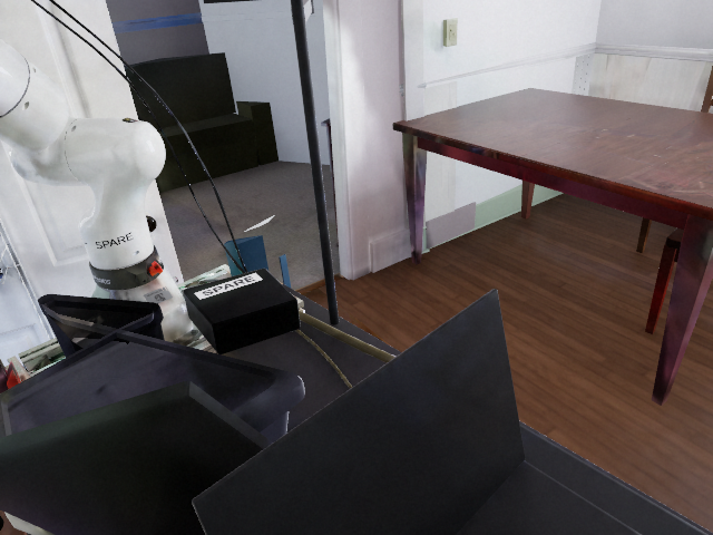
Is it the box at pixel (248, 298) or the surface at (624, 177) that's farther from the camera? -> The farther one is the surface at (624, 177).
Which is farther out, the surface at (432, 365) or the surface at (27, 339)? -> the surface at (27, 339)
I wonder if the surface at (110, 235) is further away from the camera than the surface at (2, 299). -> no
How far do you reckon the box at pixel (248, 298) is from the surface at (152, 367)? -> Around 15.7 centimetres, point to point.
Calculate the distance from the surface at (432, 365) to the surface at (624, 177). -> About 149.8 centimetres, straight-line.
How much is the distance from the surface at (27, 339) to the surface at (618, 517)? -> Looks like 161.3 centimetres.
